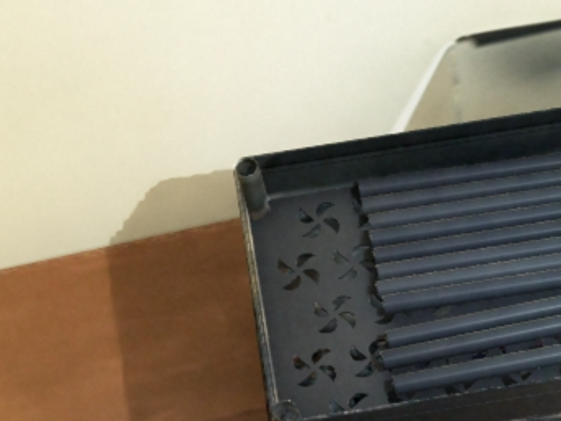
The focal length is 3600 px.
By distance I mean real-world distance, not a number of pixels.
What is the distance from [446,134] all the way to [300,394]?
19.4 cm

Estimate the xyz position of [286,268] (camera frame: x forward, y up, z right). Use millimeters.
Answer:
(2391, -38, 4)

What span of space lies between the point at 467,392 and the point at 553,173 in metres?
0.191

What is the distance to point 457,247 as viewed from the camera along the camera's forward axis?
2.274 metres

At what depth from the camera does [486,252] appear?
226.8 cm

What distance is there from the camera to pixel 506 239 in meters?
2.274

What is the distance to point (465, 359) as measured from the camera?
2.240 metres

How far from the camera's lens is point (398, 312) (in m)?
2.257

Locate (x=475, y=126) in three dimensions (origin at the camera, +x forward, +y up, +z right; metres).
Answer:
(2.286, 0.053, 0.124)

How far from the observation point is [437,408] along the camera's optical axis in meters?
2.184

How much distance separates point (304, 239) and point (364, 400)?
127 mm

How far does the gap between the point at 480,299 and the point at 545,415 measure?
11.5cm

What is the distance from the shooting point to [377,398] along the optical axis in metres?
2.230

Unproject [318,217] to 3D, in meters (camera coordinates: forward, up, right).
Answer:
(2.307, -0.005, 0.025)

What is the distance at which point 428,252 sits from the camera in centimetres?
227.4

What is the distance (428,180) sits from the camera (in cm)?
230.2

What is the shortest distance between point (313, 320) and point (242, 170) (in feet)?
0.353

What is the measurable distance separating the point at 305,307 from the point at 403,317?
62 mm
